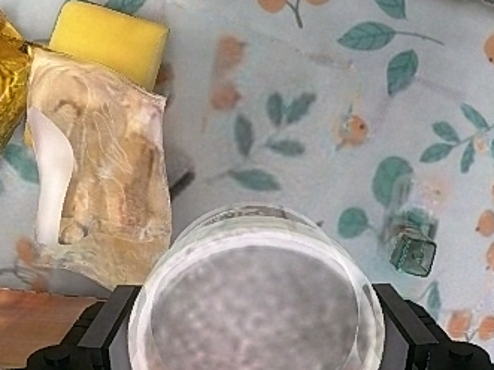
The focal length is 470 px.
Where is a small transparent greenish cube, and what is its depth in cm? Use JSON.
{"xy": [408, 261], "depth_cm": 29.4}
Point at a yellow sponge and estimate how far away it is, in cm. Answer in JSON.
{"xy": [124, 32], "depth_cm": 26.1}
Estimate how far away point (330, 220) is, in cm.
30.8
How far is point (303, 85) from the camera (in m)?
0.293
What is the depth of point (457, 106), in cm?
29.5
